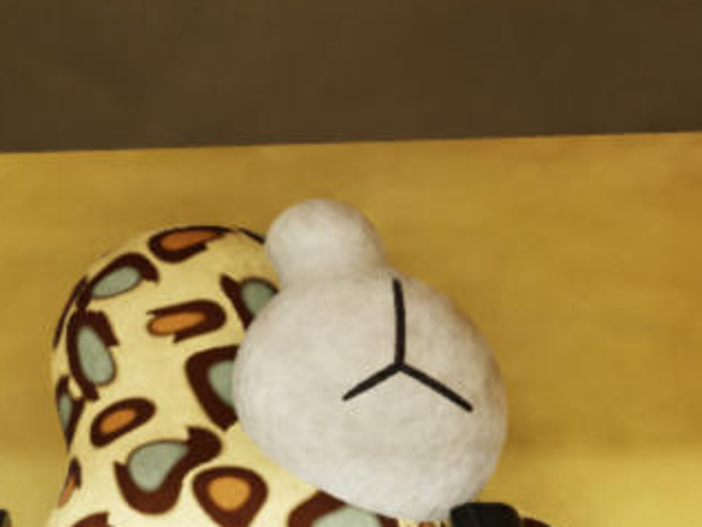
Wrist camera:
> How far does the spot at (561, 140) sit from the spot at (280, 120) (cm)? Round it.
roughly 4 cm
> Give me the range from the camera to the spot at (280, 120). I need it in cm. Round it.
roughly 20 cm
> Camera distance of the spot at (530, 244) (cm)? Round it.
roughly 20 cm
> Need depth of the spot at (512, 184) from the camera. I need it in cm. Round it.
roughly 20 cm
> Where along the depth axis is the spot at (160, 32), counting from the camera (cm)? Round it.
roughly 19 cm
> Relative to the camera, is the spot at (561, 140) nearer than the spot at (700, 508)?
no
